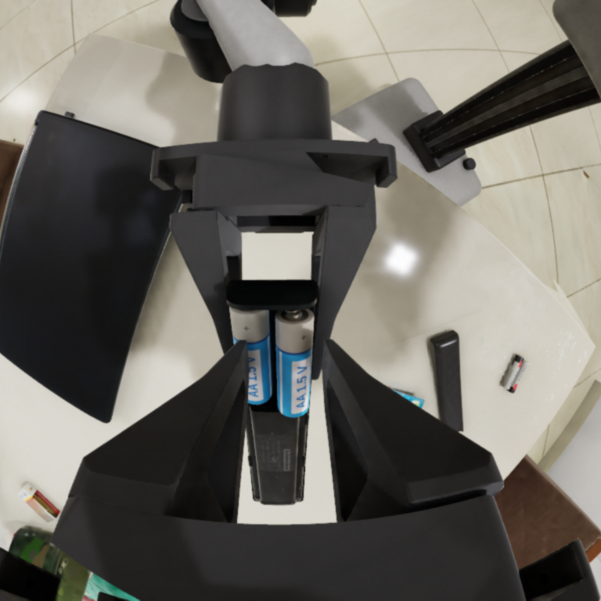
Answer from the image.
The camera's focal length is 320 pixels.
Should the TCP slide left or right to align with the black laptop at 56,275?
Left
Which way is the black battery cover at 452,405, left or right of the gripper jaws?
Right
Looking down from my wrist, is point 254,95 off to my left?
Yes
